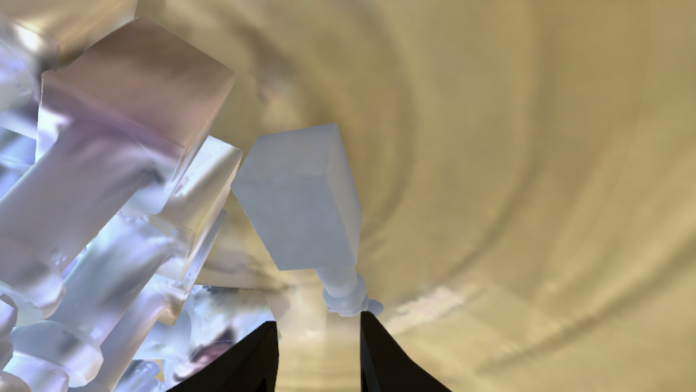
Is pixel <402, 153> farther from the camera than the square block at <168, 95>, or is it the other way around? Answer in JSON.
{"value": "pixel <402, 153>"}

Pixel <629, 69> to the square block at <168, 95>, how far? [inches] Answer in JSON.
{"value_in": 3.3}

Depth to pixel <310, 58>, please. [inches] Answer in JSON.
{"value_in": 3.2}

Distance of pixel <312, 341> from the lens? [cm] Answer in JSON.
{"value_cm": 14.4}

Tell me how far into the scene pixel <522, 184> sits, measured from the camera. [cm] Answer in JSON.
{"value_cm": 8.4}

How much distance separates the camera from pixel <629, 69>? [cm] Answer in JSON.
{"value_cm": 5.7}

